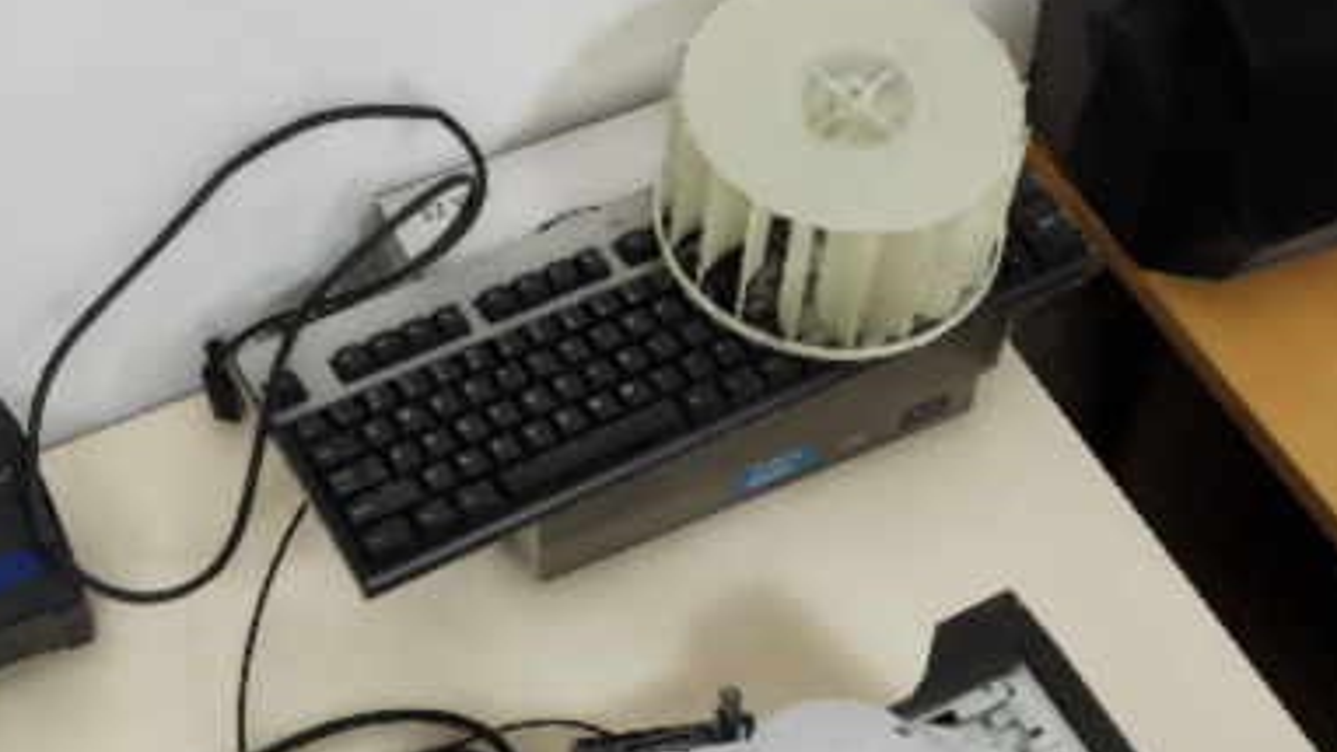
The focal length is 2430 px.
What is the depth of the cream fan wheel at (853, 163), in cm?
129.1
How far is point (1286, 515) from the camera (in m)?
1.69
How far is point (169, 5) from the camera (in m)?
1.18
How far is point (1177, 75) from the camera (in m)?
1.37
